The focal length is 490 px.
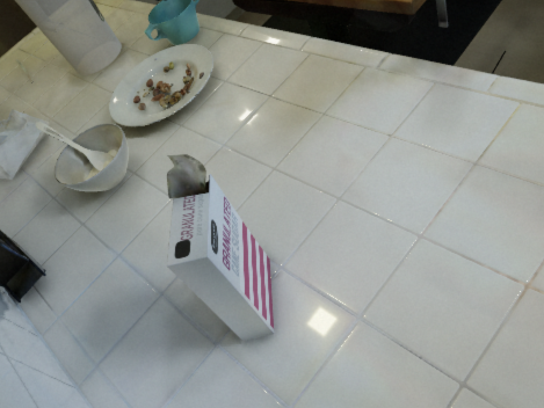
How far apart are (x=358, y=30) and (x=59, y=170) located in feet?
3.901

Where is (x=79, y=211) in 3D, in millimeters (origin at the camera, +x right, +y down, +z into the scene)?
(-307, 12, 770)

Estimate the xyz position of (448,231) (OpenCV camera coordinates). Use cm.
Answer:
(18.6, 2.9, 52.4)

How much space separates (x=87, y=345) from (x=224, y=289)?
0.873 ft

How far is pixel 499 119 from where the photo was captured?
1.923 feet

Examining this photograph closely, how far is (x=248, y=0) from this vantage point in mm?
1333

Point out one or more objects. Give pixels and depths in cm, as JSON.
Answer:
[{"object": "white plate", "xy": [123, 115], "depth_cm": 85.6}, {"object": "teal cup", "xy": [178, 19], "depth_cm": 91.4}, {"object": "granulated sugar box", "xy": [222, 266], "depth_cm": 42.6}, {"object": "white crumpled paper", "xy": [6, 139], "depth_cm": 90.1}, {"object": "translucent jug", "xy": [81, 31], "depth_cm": 96.2}, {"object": "white plastic spoon", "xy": [98, 161], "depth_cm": 79.3}]

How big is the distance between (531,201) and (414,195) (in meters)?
0.117

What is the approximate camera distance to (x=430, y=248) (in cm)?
51.9

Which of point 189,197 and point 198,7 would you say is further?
point 198,7

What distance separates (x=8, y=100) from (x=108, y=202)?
555mm

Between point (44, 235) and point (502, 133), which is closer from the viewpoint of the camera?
point (502, 133)

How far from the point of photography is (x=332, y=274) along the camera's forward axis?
0.542 m

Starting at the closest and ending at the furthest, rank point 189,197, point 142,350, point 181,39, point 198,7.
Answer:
point 189,197 < point 142,350 < point 181,39 < point 198,7

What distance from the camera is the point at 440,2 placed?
1031mm

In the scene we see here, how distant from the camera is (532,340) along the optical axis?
1.424ft

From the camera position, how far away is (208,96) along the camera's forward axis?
83.0cm

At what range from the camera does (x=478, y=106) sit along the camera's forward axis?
2.000ft
